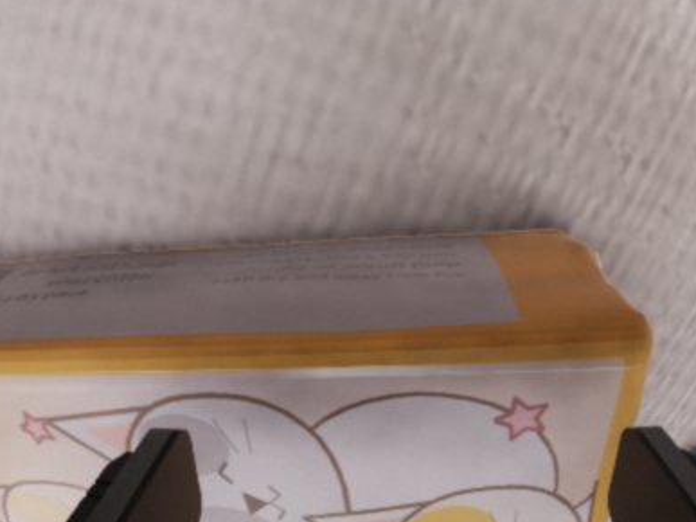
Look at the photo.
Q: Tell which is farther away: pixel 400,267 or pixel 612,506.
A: Pixel 400,267.
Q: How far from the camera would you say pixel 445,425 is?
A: 131 millimeters.
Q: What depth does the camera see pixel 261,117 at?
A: 174 millimeters.
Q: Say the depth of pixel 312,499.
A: 141 millimeters.
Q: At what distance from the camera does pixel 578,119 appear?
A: 171 millimeters.
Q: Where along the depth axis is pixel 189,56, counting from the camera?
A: 166 millimeters.
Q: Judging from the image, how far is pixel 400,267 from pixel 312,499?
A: 68 millimeters.
